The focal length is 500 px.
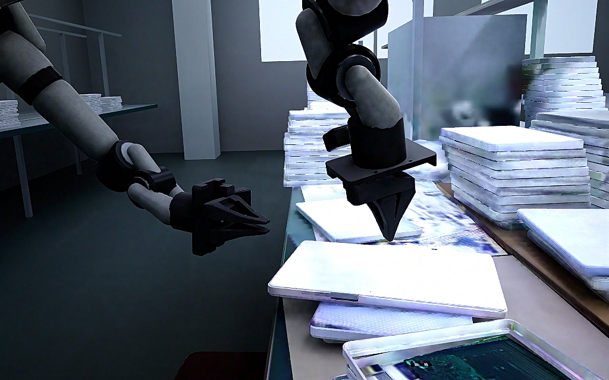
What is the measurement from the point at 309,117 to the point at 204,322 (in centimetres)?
123.6

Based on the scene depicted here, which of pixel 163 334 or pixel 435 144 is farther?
pixel 163 334

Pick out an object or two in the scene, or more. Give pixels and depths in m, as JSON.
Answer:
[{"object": "pale rectangular slab", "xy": [493, 214], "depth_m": 0.820}, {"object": "brown board", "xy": [561, 283], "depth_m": 0.605}]

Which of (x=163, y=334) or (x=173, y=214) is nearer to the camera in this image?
(x=173, y=214)

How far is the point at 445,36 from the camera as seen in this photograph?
1.640 meters

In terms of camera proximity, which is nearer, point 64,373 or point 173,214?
point 173,214

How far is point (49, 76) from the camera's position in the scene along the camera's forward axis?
0.708 meters

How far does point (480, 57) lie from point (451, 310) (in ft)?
4.471

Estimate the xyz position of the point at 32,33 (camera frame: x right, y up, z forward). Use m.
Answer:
(-0.390, 0.225, 0.713)

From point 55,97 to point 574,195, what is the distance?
2.658 feet

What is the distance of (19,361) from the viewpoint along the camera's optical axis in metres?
1.855

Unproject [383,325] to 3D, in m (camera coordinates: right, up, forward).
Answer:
(0.076, -0.131, 0.478)

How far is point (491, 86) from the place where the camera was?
1674 mm

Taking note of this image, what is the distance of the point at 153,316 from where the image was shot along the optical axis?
7.146 feet

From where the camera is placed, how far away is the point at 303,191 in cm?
117.6

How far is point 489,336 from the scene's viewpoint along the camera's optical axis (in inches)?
16.89

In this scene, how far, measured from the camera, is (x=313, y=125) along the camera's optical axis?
1230mm

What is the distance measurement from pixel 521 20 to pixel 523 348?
1.500 metres
